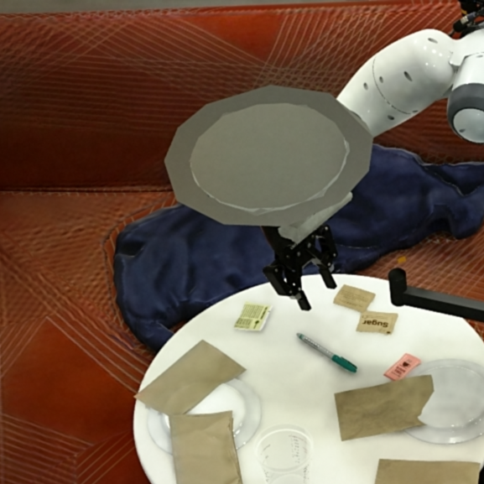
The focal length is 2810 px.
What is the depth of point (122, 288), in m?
5.166
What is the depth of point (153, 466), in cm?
453.3
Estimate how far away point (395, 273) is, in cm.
371.6
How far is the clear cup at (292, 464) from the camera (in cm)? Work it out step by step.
Physical size ≈ 8.4 cm
Edge pixels: (260, 464), (311, 464)
Apparent size = 311 − 260 = 51 px
Depth = focal length × physical size / apparent size = 2810 × 8.4 / 51 = 462.8 cm
